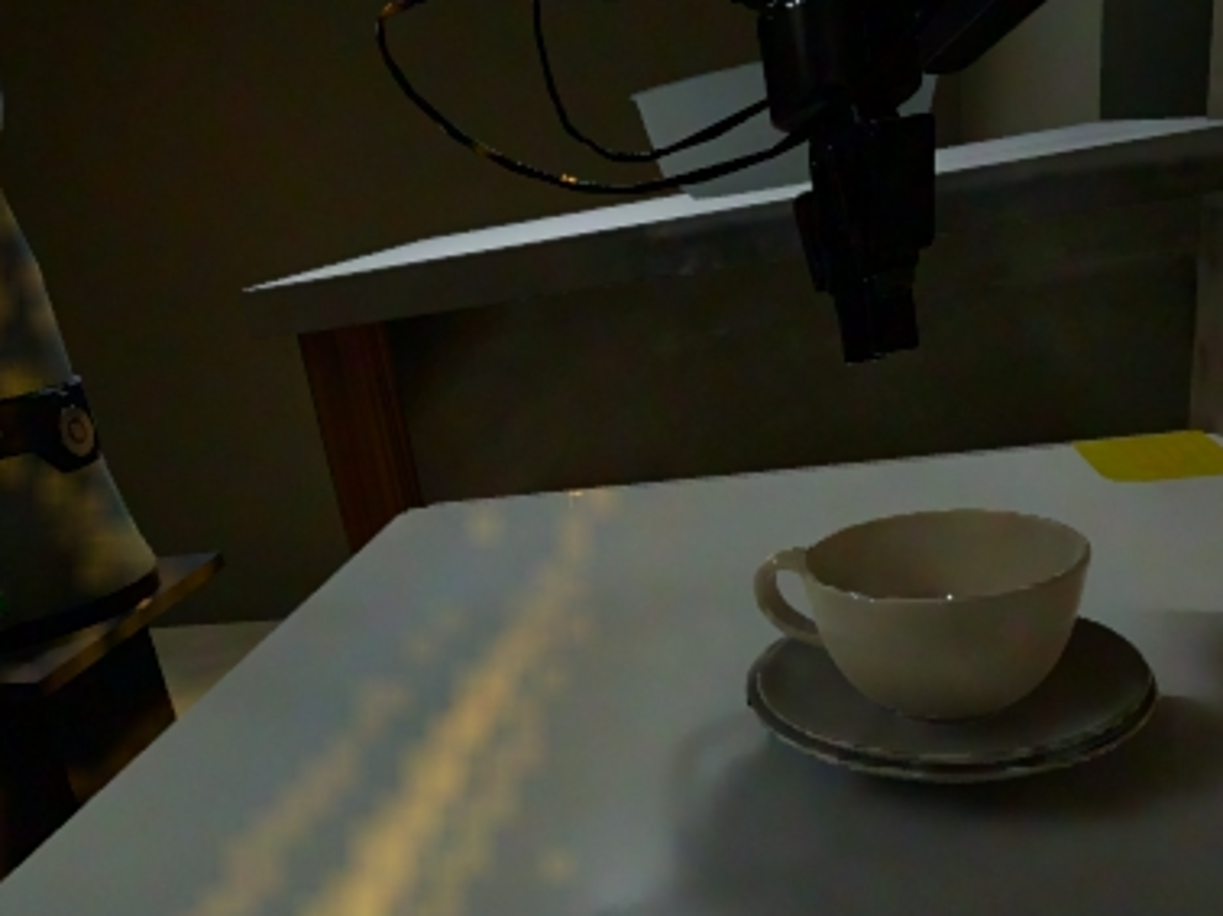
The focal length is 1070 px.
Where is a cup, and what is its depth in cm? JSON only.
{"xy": [994, 619], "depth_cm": 37.4}
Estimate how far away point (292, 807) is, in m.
0.473
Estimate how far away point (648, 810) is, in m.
0.422
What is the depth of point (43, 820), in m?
0.757
